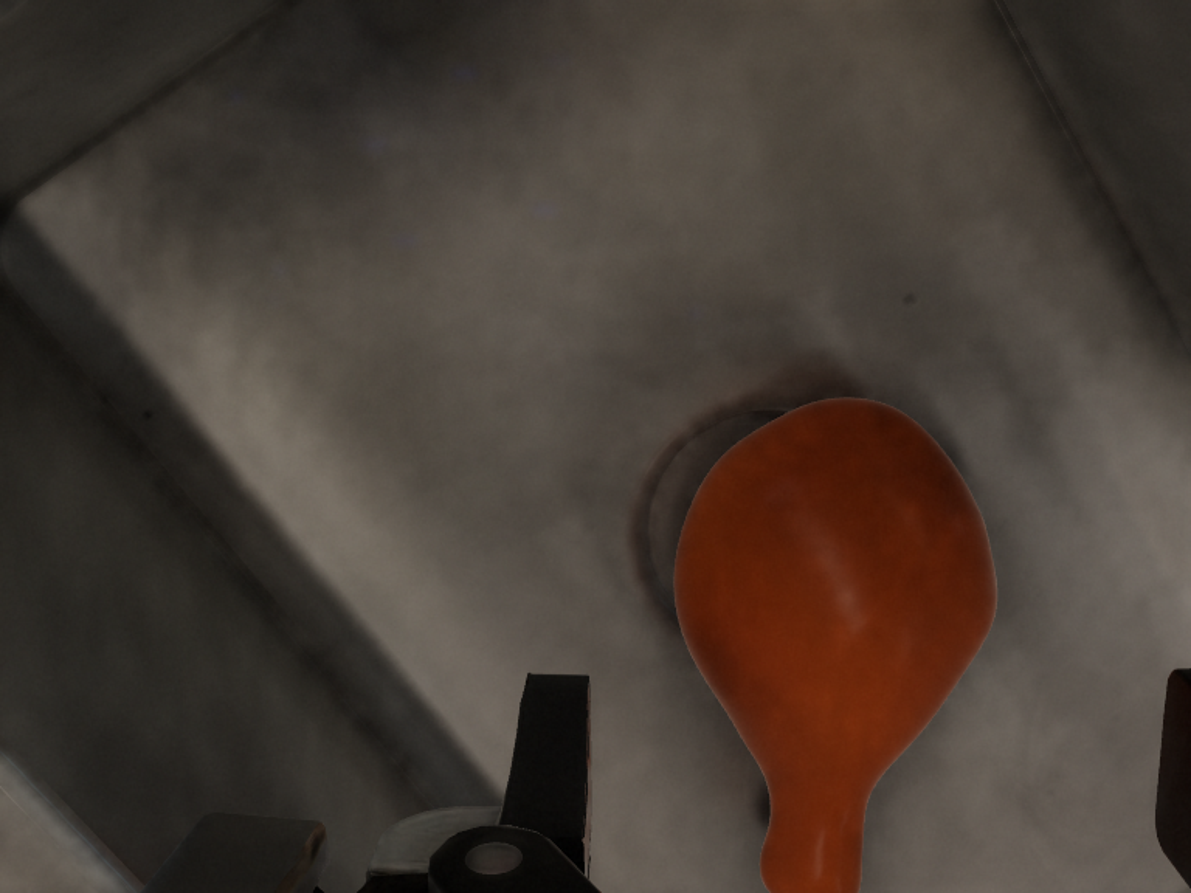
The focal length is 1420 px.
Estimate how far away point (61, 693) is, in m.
0.15
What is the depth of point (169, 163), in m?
0.19
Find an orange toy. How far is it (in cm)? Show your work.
Position in the image: (822, 596)
Edges: (710, 688), (996, 594)
Apparent size = sqrt((996 - 710)^2 + (688 - 594)^2) = 301 px
Real size: about 4.3 cm
Depth = focal length * real size / apparent size = 1420 * 4.3 / 301 = 20.3 cm
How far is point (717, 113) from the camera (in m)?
0.20
